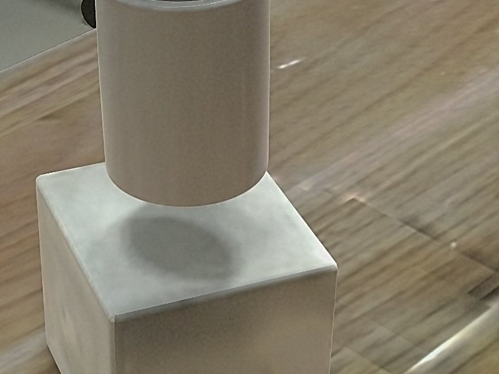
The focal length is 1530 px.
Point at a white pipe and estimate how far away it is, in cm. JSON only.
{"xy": [156, 122], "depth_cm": 29.1}
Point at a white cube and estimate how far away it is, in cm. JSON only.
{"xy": [169, 363], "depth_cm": 31.6}
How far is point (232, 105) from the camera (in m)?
0.291
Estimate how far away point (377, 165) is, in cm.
43.7
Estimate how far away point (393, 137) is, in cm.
44.9
